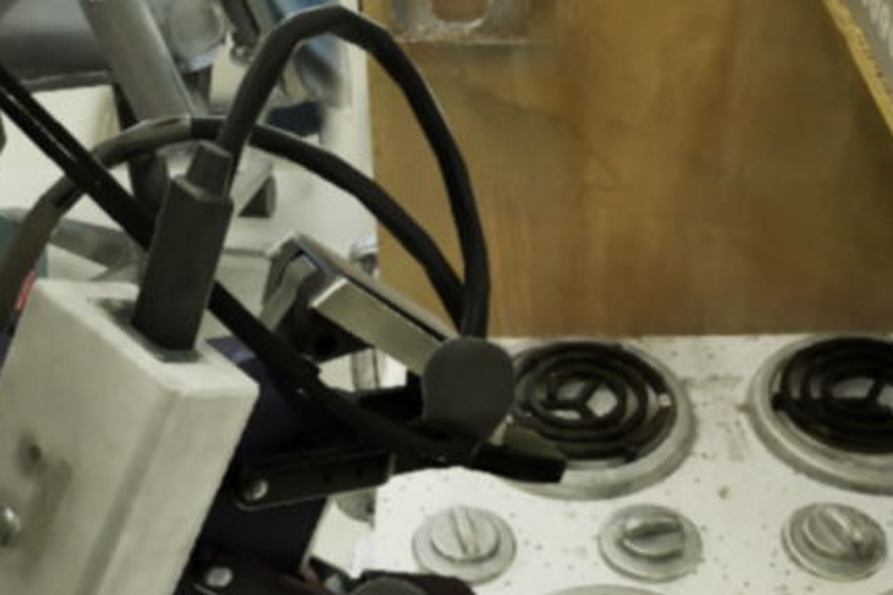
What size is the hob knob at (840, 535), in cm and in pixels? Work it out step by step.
Physical size: about 3.5 cm
Opposite edges: (806, 518), (868, 549)
Apparent size = sqrt((868 - 806)^2 + (549 - 518)^2) = 69 px
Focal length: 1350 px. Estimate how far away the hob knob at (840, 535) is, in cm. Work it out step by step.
Distance = focal length * physical size / apparent size = 1350 * 3.5 / 69 = 68.5 cm
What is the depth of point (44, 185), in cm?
208.7
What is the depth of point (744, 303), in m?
0.822
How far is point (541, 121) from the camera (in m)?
0.743
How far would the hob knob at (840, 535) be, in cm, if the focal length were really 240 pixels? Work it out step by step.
Distance = focal length * physical size / apparent size = 240 * 3.5 / 69 = 12.2 cm
